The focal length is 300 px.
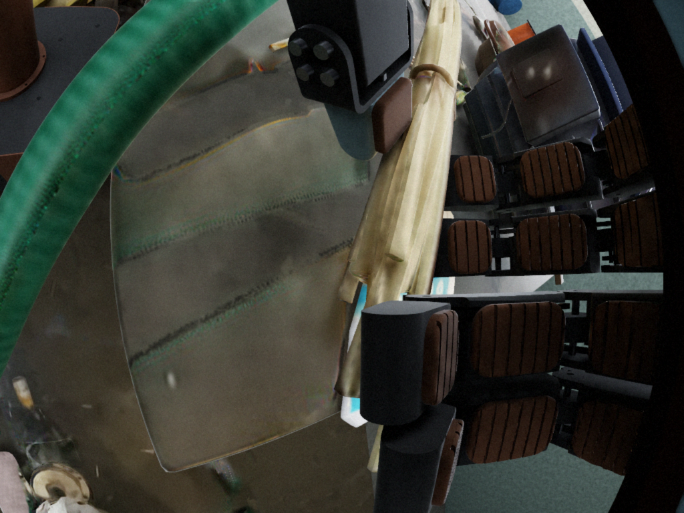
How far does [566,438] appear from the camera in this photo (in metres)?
0.060

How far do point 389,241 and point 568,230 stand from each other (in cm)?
6.0

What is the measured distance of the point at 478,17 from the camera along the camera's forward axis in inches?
17.16

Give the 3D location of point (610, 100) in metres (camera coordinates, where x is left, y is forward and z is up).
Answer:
(-0.225, 0.157, 0.131)

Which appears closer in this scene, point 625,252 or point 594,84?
point 625,252

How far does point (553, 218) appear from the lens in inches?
3.16

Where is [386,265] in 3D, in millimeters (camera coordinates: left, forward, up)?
(-11, 76, -2)

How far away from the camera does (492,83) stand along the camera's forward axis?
0.221m

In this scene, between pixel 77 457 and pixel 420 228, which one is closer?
pixel 420 228

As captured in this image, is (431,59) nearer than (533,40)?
Yes

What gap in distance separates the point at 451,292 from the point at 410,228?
6.13 inches

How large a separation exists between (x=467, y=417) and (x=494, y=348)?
0.020 meters

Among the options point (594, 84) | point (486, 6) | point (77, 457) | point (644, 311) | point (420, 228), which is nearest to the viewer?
point (644, 311)

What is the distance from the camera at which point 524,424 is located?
0.058 meters

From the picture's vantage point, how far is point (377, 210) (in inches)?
3.24

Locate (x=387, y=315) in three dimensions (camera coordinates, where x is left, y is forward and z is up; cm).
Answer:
(-0.7, 4.6, -0.9)

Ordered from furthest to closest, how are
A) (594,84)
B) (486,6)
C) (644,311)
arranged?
(486,6), (594,84), (644,311)

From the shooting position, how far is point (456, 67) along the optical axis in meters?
0.103

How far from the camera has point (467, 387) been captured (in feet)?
0.225

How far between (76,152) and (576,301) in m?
0.136

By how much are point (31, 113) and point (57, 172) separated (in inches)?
29.20

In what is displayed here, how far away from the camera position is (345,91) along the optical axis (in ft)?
0.196
